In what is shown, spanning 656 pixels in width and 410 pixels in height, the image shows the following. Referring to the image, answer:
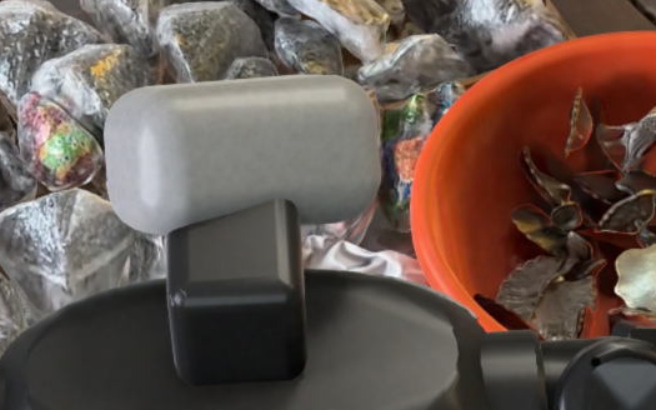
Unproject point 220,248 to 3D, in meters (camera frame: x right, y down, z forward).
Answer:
(-0.063, 0.025, 1.937)

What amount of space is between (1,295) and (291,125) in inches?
32.05

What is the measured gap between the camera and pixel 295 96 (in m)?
1.968

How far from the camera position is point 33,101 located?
111.66 inches

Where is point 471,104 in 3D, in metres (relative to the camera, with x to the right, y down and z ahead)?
(0.123, -0.086, 2.828)

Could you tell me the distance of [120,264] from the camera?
2.791 metres

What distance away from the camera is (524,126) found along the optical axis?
113.57 inches

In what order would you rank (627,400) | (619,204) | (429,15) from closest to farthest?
1. (627,400)
2. (619,204)
3. (429,15)

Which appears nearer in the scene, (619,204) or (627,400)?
(627,400)

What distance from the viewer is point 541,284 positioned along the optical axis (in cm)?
281.4

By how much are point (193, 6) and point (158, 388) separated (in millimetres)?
953

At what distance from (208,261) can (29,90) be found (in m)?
0.977

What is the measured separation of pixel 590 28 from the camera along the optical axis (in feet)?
13.284

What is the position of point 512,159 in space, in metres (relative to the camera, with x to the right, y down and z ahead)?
(0.162, -0.040, 2.889)

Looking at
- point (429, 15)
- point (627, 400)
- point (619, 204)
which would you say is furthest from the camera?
point (429, 15)

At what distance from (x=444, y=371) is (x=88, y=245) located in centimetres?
82.0

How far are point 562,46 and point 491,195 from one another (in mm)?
143

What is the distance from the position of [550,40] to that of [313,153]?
1.023 meters

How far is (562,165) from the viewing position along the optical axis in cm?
291.3

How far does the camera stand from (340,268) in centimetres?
281.4

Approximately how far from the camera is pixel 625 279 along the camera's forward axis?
2760mm
